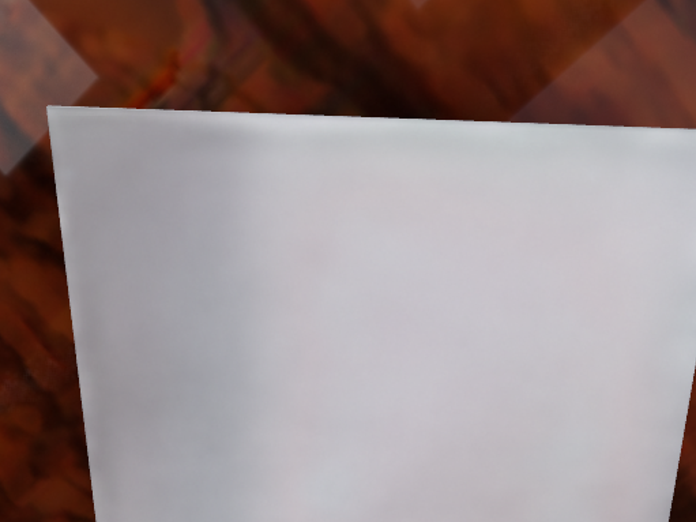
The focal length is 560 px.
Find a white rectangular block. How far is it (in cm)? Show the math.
Location: (499, 363)
Opposite edges: (77, 369), (690, 392)
Size in the image = √((690 - 77)² + (392 - 369)²) = 613 px
Real size ≈ 9.2 cm
Distance from the camera = focal length × real size / size in the image = 560 × 9.2 / 613 = 8.4 cm
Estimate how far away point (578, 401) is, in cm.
8.4
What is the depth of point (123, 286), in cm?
8.1
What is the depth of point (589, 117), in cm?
12.7
